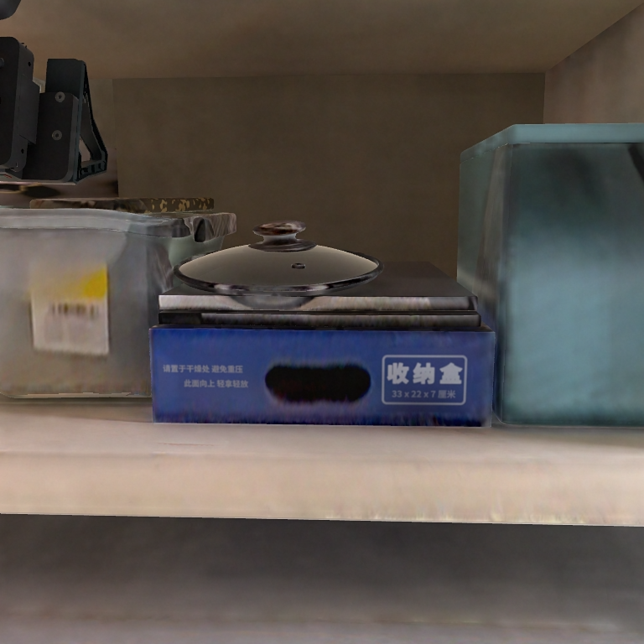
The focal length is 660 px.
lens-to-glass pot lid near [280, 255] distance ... 0.46 m.
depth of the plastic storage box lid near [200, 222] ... 0.49 m.
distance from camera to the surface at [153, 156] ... 0.81 m.
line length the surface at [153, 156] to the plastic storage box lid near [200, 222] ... 0.36 m.
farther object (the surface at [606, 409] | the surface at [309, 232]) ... The surface at [309, 232].
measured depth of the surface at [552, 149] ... 0.40 m.
